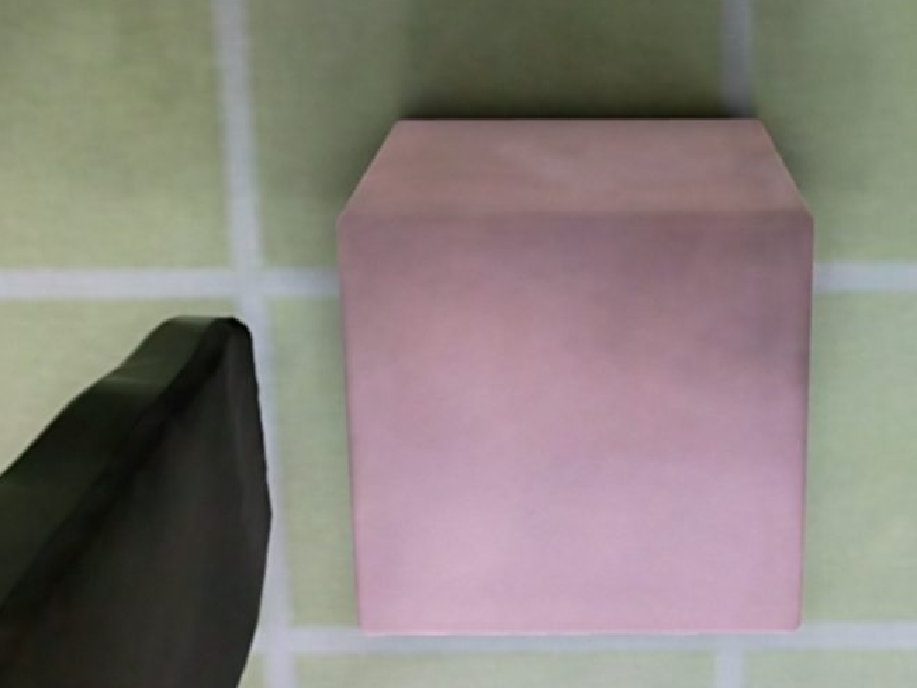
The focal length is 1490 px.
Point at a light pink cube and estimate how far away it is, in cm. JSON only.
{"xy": [530, 290], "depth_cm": 11.0}
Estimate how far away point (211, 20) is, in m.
0.140
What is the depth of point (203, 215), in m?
0.144
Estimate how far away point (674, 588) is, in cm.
11.6
